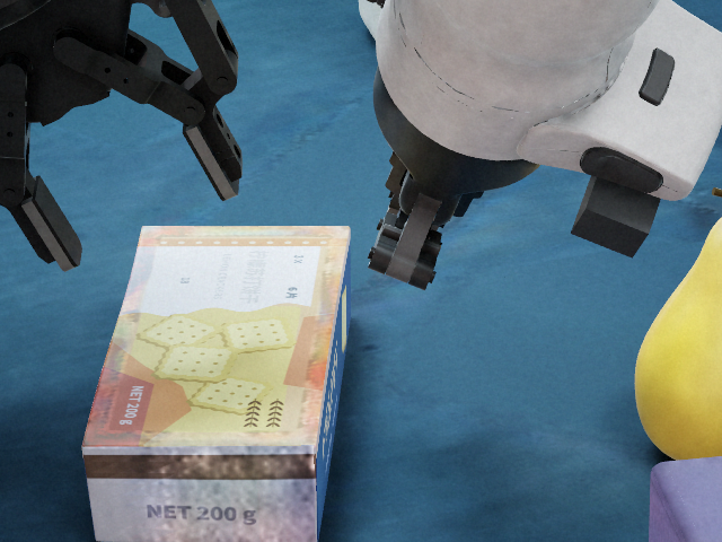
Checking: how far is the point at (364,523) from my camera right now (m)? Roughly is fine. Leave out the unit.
1.2
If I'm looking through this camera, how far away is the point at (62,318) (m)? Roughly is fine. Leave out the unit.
1.4
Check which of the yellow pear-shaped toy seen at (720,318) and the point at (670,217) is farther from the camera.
point at (670,217)
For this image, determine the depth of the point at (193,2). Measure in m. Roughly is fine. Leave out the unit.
1.2
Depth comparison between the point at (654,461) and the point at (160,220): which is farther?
point at (160,220)
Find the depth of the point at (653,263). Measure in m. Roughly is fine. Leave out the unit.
1.5
